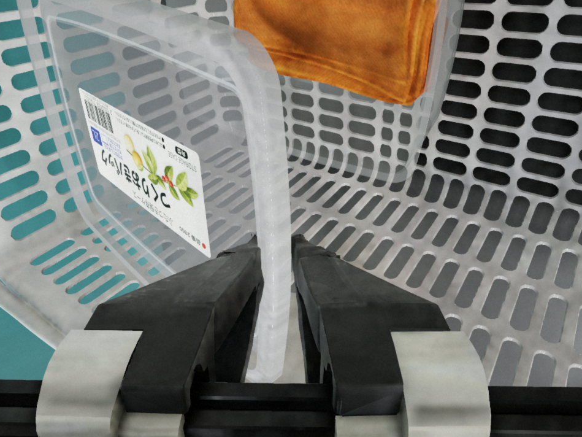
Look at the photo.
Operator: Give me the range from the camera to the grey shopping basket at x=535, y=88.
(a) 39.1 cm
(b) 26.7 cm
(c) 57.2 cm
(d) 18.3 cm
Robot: b
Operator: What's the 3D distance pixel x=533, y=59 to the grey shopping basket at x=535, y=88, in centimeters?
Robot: 1.7 cm
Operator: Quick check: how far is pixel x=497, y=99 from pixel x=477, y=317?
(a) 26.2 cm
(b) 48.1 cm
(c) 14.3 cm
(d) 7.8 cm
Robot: c
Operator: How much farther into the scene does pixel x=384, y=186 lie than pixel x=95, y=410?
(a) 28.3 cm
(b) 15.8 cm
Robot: a
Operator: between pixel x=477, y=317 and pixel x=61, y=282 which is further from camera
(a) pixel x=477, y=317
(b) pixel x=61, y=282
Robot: b
